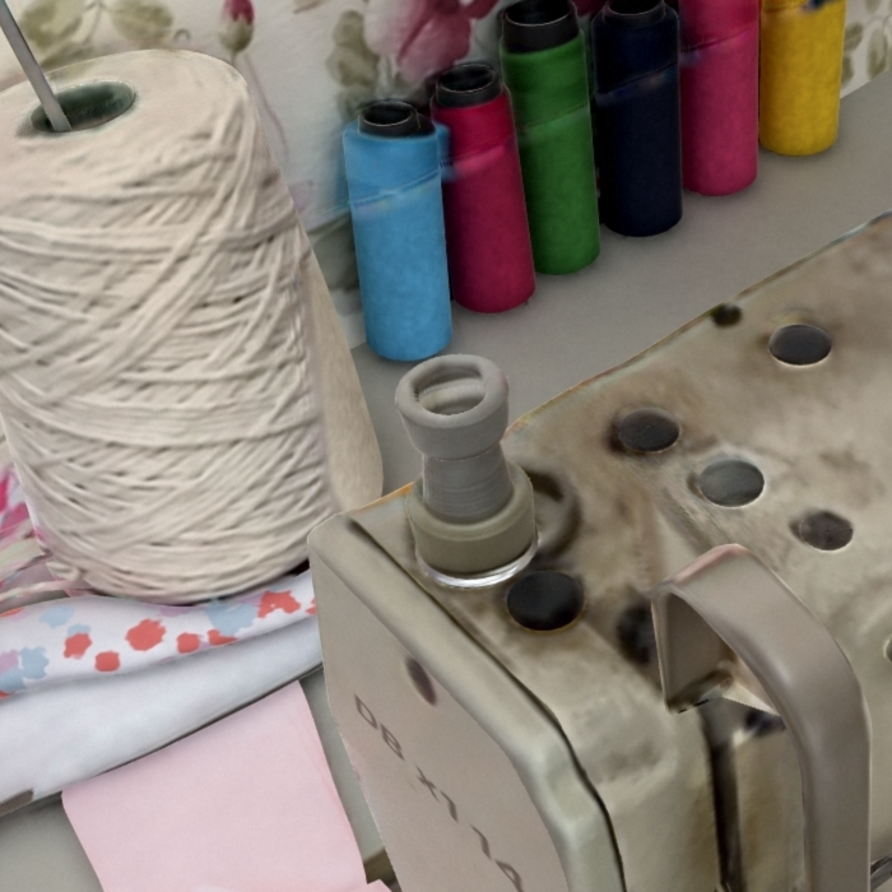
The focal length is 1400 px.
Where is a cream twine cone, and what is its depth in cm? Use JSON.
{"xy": [165, 416], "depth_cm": 44.8}
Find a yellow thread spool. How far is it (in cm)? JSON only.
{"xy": [784, 101], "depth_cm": 68.1}
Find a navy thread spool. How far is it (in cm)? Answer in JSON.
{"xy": [653, 170], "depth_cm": 64.0}
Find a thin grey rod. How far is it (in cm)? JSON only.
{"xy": [19, 49], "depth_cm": 40.5}
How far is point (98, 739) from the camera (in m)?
0.47
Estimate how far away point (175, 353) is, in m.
0.44
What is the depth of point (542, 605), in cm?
20.4
